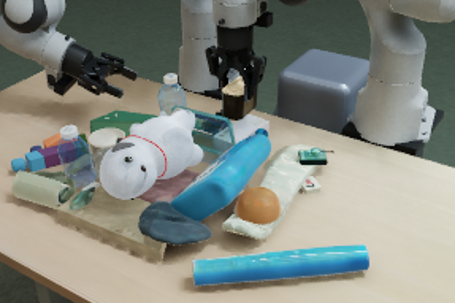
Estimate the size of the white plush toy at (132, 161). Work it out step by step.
Physical span: about 21.6 cm
Edges: (99, 180), (193, 128)
Apparent span = sqrt((193 - 99)^2 + (180 - 128)^2) = 107 px
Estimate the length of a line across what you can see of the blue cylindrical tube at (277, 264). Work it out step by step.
Physical span: about 29.1 cm
Edges: (192, 273), (369, 256)
Apparent span = sqrt((369 - 192)^2 + (273 - 256)^2) = 178 px
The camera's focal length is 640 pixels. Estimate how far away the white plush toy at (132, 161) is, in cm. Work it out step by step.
Depth = focal length * physical span / apparent span = 640 * 21.6 / 107 = 129.2 cm
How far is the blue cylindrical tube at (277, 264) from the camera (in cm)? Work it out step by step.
Depth = focal length * physical span / apparent span = 640 * 29.1 / 178 = 104.6 cm
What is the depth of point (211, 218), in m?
1.21
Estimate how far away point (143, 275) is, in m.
1.08
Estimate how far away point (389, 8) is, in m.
1.29
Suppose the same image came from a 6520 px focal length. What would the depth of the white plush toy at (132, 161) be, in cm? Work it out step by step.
Depth = focal length * physical span / apparent span = 6520 * 21.6 / 107 = 1316.2 cm
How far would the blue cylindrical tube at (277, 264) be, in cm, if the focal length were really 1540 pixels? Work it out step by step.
Depth = focal length * physical span / apparent span = 1540 * 29.1 / 178 = 251.8 cm
